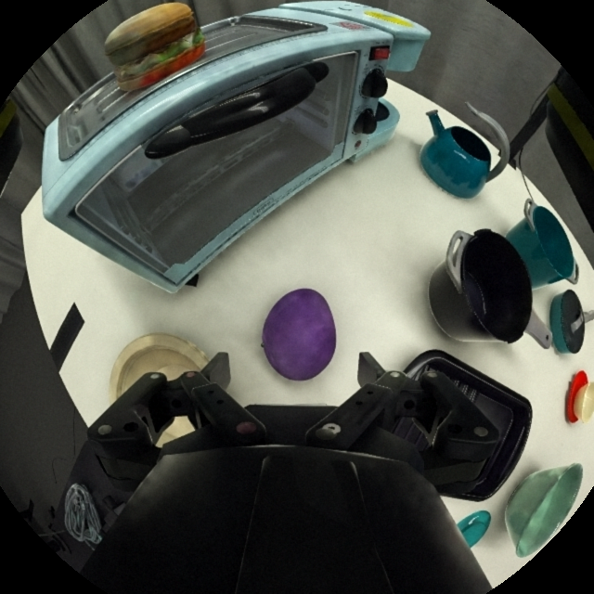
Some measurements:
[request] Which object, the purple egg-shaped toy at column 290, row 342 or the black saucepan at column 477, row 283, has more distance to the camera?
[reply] black saucepan
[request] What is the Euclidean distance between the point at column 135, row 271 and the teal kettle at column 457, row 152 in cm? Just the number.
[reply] 40.9
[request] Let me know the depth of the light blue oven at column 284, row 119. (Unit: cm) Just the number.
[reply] 15.7
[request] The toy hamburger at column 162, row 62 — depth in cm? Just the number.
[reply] 9.1
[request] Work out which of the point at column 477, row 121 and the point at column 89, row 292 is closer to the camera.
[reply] point at column 89, row 292
